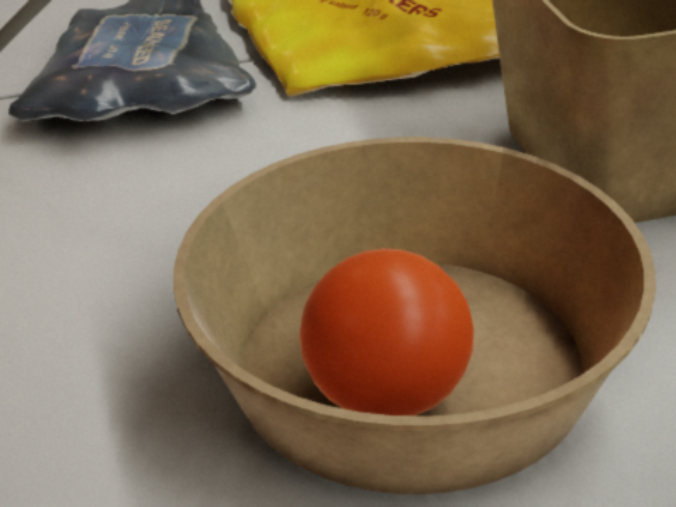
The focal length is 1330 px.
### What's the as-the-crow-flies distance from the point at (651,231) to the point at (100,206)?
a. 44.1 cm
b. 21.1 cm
b.

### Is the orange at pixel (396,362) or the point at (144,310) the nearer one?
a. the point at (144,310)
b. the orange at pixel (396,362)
b.

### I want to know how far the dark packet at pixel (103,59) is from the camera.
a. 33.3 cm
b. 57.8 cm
b.

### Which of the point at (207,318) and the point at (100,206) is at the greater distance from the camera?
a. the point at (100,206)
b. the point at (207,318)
a.

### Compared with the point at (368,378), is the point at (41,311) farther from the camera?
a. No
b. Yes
b.

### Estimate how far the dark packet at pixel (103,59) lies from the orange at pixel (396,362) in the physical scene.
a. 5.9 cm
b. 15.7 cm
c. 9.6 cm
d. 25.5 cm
d.

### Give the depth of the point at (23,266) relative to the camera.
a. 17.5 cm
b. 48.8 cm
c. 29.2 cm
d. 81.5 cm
b.

